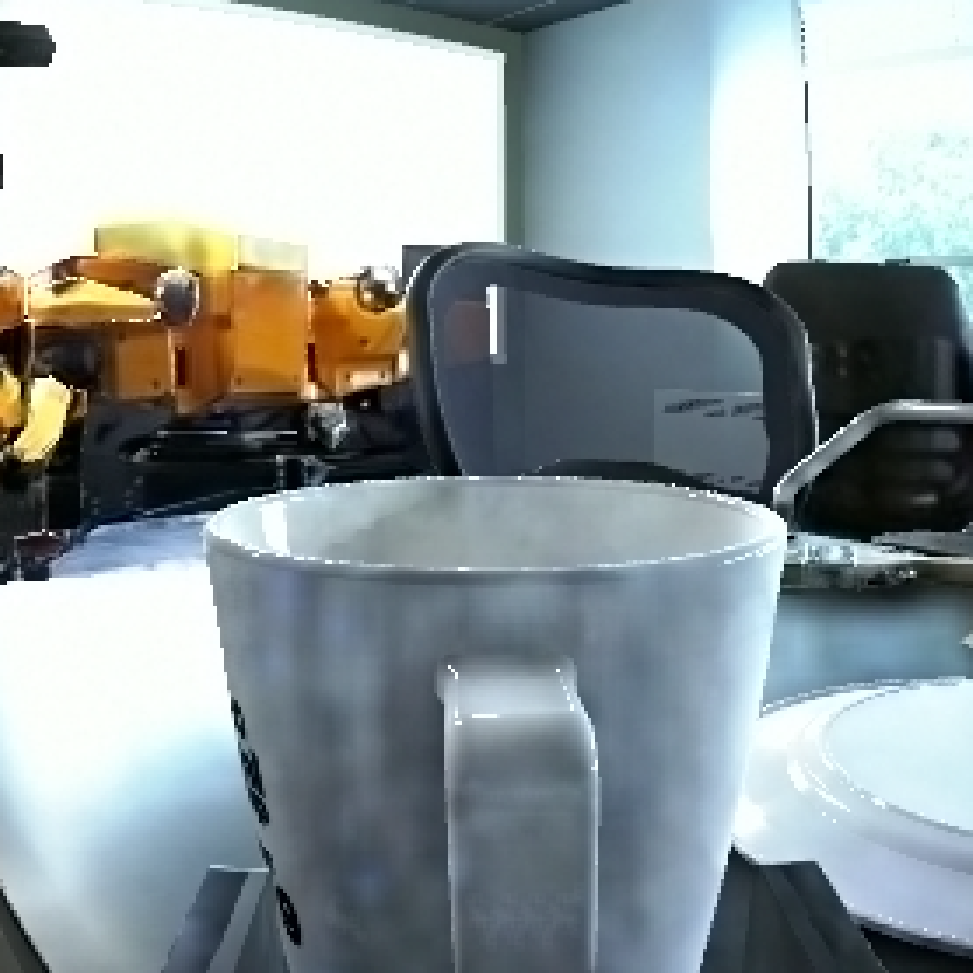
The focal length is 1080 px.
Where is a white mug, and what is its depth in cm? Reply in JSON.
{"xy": [512, 677], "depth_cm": 12.3}
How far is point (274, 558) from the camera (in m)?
0.141
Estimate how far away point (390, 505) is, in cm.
21.6
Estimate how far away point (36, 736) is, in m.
0.314
